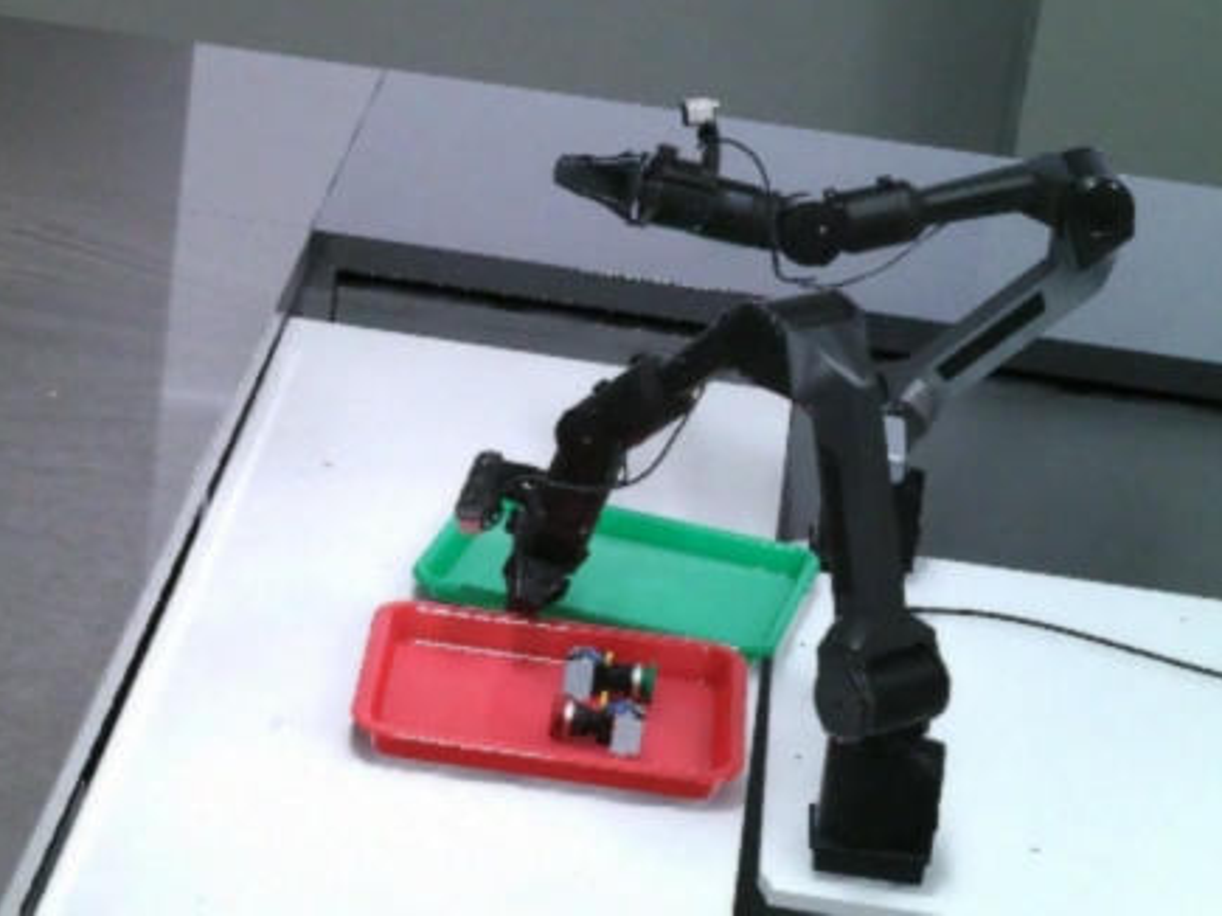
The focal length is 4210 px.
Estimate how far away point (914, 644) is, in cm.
326.4
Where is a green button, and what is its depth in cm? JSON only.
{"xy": [596, 672], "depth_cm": 348.8}
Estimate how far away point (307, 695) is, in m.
3.456
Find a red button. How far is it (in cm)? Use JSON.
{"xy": [591, 720], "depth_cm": 341.0}
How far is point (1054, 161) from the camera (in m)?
3.718
